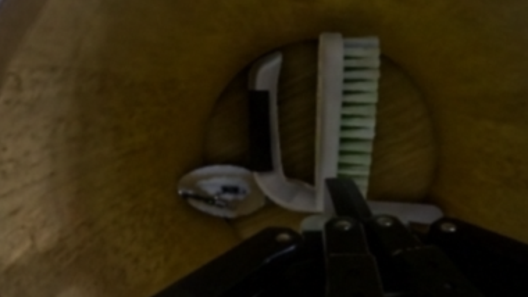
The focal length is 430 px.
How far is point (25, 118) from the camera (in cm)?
13.0
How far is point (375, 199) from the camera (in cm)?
28.5
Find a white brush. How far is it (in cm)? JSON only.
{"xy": [343, 122], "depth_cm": 22.6}
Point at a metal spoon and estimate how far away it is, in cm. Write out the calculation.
Position in the image: (217, 199)
Edges: (226, 165), (226, 216)
Size in the image = 216 - 165 = 51 px
Real size ≈ 3.1 cm
Distance = focal length · real size / size in the image = 430 · 3.1 / 51 = 26.1 cm
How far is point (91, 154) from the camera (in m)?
0.18
